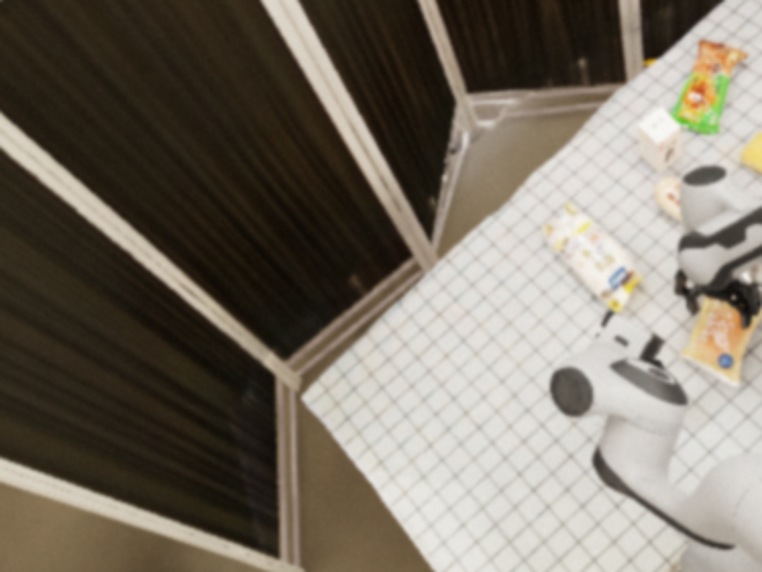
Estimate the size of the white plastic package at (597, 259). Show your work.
Physical size ≈ 21.1 cm
Edge pixels: (557, 219), (630, 292)
Size in the image = √((630 - 557)² + (292 - 219)²) = 103 px
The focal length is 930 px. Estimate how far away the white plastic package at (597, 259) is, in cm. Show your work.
Depth = focal length · physical size / size in the image = 930 · 21.1 / 103 = 190.5 cm
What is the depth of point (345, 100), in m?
2.068
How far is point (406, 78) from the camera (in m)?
2.435
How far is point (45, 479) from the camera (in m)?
1.504
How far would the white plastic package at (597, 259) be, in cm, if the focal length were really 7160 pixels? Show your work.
Depth = focal length · physical size / size in the image = 7160 · 21.1 / 103 = 1466.8 cm
